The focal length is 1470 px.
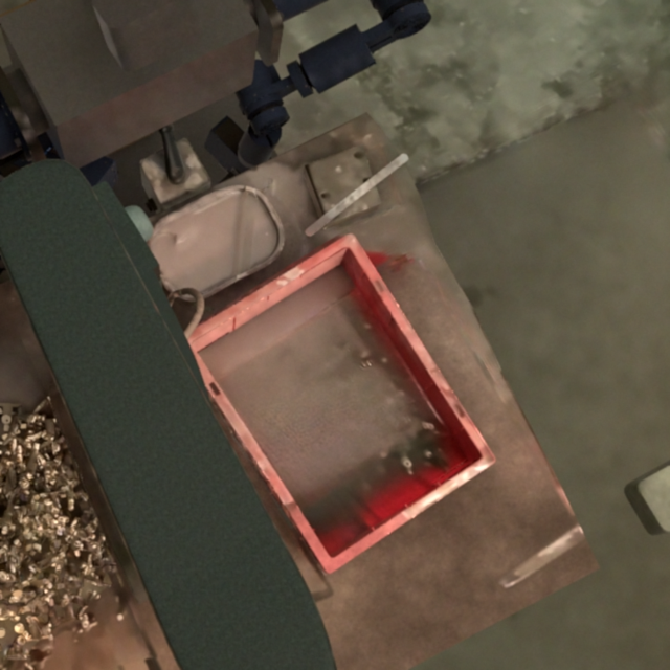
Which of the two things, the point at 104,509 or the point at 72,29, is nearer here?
the point at 72,29

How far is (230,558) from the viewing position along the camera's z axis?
60.66 inches

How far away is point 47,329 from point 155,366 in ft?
0.398

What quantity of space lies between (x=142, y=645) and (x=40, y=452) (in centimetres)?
32.2

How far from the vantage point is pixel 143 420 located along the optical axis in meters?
1.559

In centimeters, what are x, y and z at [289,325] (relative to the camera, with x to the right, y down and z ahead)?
(-6.9, -1.5, 223.8)

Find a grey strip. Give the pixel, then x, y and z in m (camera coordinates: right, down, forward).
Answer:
(377,179), at (0.066, -0.242, 2.291)

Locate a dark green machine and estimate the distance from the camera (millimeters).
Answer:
[91,276], 1582 millimeters

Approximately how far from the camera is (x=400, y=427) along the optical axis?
2.225 m

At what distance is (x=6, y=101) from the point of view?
1873 millimetres

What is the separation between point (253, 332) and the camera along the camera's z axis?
2.230 m

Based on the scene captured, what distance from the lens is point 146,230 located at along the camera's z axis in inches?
70.58

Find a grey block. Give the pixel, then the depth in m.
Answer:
[340,166], 2.291 m

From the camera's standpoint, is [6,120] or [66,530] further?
[66,530]

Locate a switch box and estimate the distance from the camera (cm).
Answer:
[154,179], 226.8 cm

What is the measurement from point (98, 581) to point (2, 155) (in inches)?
25.28

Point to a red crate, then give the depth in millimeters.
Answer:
[335, 459], 2207 millimeters

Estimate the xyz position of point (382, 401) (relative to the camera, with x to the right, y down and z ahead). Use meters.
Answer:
(0.072, 0.101, 2.231)

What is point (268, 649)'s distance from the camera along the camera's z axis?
5.011 feet

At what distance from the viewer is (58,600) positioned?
84.18 inches

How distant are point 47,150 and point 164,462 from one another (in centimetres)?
73.9

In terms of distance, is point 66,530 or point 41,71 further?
point 66,530
